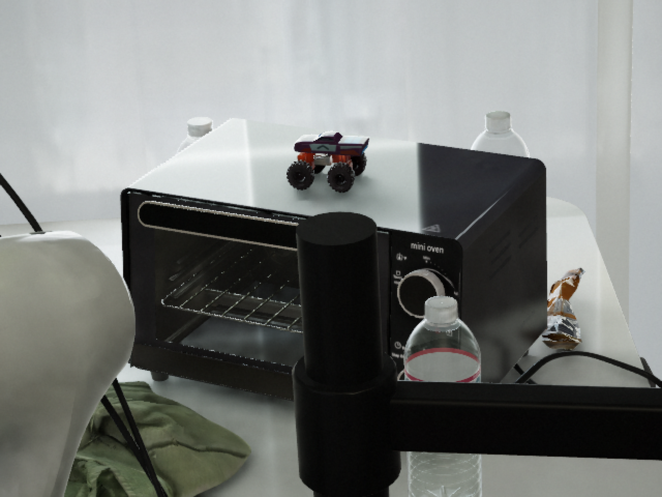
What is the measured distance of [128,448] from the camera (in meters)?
1.643

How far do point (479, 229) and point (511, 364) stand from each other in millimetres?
180

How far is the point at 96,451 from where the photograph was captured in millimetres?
1655

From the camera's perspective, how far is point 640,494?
1595mm

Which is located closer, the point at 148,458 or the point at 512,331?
the point at 148,458

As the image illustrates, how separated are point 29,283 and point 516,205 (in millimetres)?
770

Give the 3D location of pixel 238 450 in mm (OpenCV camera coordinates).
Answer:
(-84, 183, 1666)

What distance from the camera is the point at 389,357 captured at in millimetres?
753

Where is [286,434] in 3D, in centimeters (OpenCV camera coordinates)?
(-4.2, 17.4, 172.1)

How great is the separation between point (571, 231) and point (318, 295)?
141.0 cm

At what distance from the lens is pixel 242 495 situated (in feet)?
5.345

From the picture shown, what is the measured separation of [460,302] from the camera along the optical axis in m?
1.620

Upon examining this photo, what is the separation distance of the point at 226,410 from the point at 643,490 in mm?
413

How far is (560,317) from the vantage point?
1.866 meters

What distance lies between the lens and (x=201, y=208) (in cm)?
172.4

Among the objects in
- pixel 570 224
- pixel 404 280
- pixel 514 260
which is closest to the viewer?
pixel 404 280

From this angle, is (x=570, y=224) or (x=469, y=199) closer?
(x=469, y=199)
